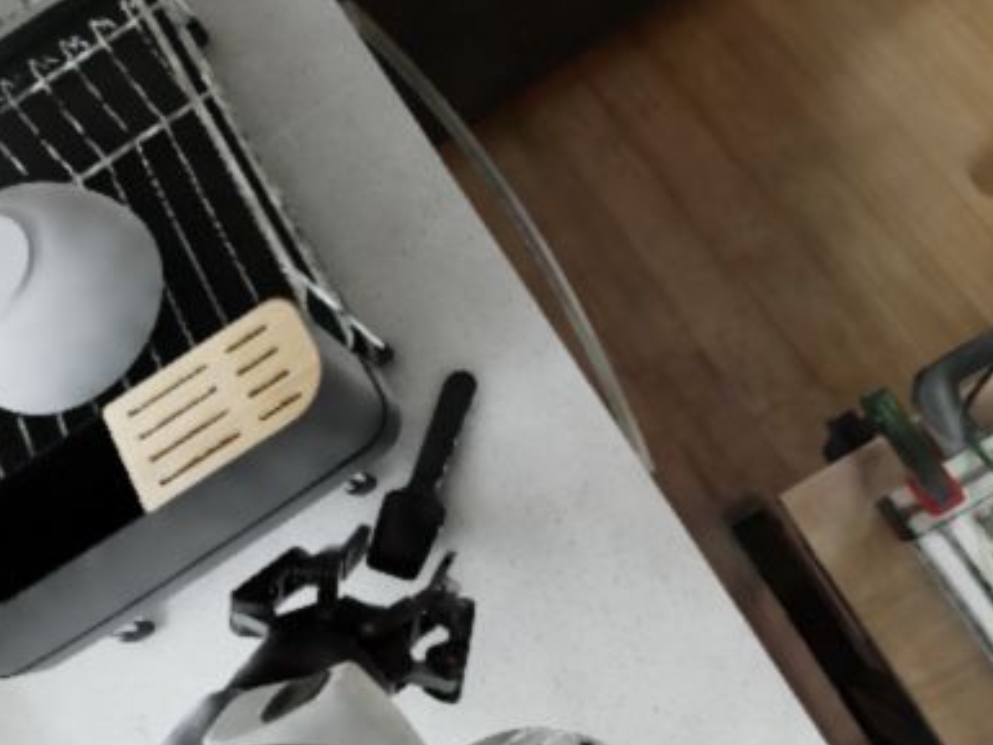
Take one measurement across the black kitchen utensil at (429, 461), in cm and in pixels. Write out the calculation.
Physical size ~ 14.9 cm
Edge pixels: (392, 574), (459, 371)
Apparent size = sqrt((459 - 392)**2 + (574 - 371)**2) = 214 px
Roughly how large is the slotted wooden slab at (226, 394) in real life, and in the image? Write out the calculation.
Physical size ~ 11.0 cm
Edge pixels: (124, 461), (311, 339)
Apparent size = sqrt((311 - 124)**2 + (461 - 339)**2) = 223 px
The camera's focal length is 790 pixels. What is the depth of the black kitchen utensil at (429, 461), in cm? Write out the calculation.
Distance from the camera = focal length * physical size / apparent size = 790 * 14.9 / 214 = 55.0 cm
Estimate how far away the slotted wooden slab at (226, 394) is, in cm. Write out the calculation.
Distance from the camera = focal length * physical size / apparent size = 790 * 11.0 / 223 = 39.0 cm
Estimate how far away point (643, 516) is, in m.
0.528
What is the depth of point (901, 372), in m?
1.399
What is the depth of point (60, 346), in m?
0.474
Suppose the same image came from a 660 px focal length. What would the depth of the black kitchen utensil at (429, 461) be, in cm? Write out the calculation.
Distance from the camera = focal length * physical size / apparent size = 660 * 14.9 / 214 = 46.0 cm
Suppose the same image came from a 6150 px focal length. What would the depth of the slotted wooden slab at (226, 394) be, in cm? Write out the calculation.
Distance from the camera = focal length * physical size / apparent size = 6150 * 11.0 / 223 = 303.4 cm
